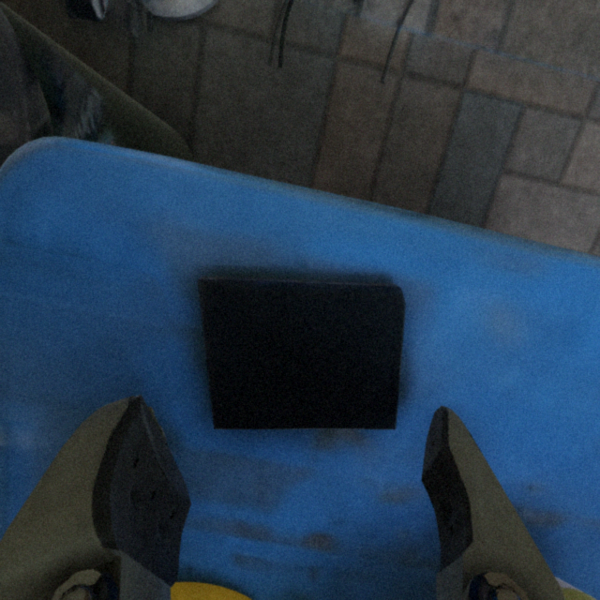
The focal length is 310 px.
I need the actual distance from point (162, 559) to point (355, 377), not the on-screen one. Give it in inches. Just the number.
2.9
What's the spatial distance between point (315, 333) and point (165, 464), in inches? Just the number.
2.3
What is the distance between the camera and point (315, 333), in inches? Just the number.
4.0
